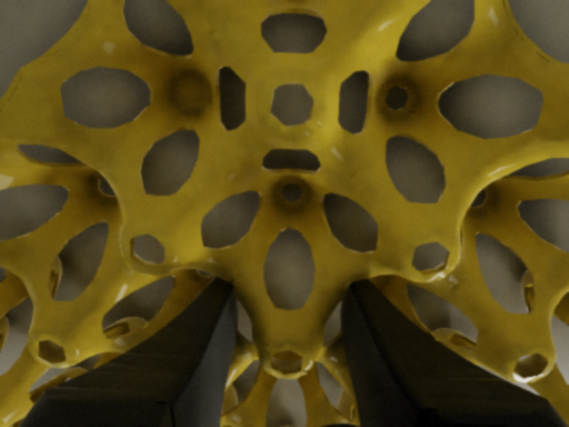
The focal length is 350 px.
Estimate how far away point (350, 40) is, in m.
0.08
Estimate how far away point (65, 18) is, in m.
0.11
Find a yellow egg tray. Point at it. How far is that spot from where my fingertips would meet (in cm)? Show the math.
Where the fingertips would meet: pixel (290, 292), depth ≈ 12.3 cm
Yellow egg tray: pixel (68, 343), depth ≈ 9.9 cm
Ahead = object depth - fingertip depth = 9.9 - 12.3 = -2.4 cm
Right of the fingertips ≈ -6.3 cm
Down from the fingertips ≈ 0.9 cm
Distance = √(ahead² + right² + down²) = √((-2.4)² + (-6.3)² + 0.9²) = 6.8 cm
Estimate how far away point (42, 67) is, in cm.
8.3
